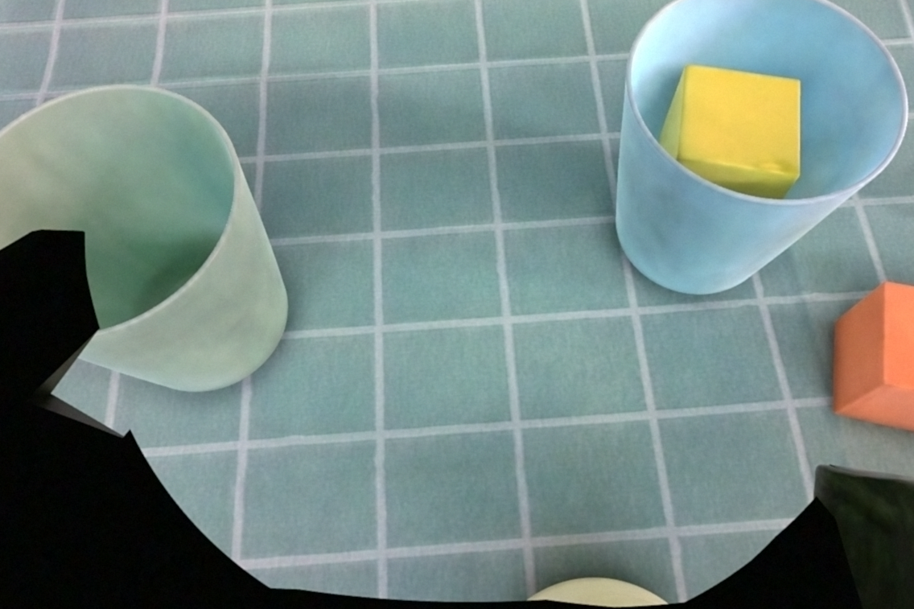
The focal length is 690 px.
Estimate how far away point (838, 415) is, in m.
0.237
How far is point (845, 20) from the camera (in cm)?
19.9
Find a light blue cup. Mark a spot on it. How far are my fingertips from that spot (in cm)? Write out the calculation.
Where the fingertips would meet: pixel (472, 529), depth ≈ 10.1 cm
Light blue cup: pixel (863, 99), depth ≈ 20.3 cm
Forward = object depth - fingertip depth = 20.3 - 10.1 = 10.2 cm
Right of the fingertips ≈ 11.3 cm
Down from the fingertips ≈ -9.4 cm
Total distance = sqrt(forward^2 + right^2 + down^2) = sqrt(10.2^2 + 11.3^2 + (-9.4)^2) = 17.9 cm
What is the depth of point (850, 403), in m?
0.226
